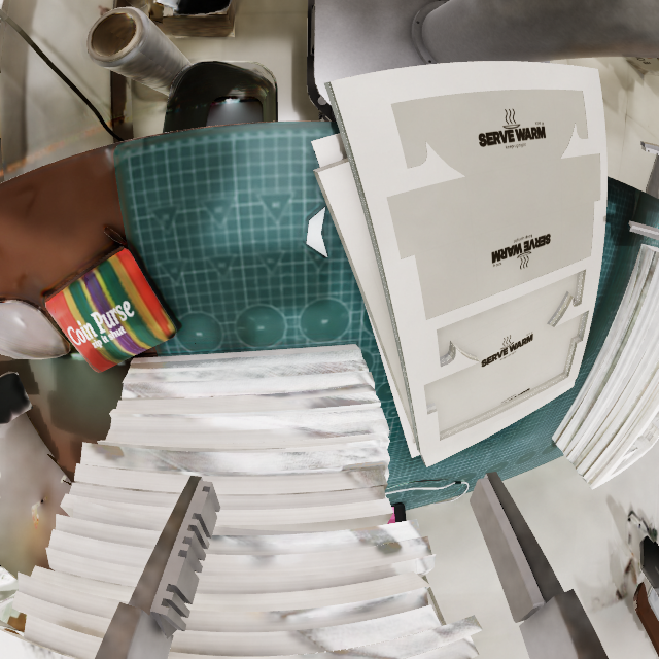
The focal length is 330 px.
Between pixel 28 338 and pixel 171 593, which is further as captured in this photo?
pixel 28 338

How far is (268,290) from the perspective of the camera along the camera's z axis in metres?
0.265

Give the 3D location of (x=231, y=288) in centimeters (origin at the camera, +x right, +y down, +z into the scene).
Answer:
(-8.0, -3.3, 25.8)

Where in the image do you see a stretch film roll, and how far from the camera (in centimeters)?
(120, 32), 29.9 centimeters

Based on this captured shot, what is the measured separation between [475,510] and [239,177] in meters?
0.237

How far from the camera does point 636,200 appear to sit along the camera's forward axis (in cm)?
27.2

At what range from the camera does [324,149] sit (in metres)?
0.209

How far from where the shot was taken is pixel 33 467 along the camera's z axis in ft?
0.934

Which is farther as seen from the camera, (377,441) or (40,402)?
(40,402)

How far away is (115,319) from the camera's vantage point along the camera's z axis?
0.231 metres

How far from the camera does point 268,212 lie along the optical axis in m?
0.231

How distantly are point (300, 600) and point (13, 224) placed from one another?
1.157ft

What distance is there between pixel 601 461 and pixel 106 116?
1.304 meters

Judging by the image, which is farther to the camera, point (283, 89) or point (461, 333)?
point (283, 89)

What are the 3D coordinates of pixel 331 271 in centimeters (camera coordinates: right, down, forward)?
(0.1, -4.8, 26.6)

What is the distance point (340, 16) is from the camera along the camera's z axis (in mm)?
407

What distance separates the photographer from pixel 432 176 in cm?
20.8

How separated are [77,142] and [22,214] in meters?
0.499
